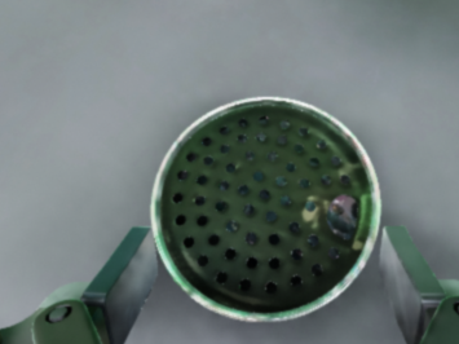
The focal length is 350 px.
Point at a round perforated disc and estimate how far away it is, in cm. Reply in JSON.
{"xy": [281, 193], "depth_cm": 13.9}
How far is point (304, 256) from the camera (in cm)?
12.8
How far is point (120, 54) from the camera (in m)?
0.211
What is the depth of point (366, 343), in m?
0.145
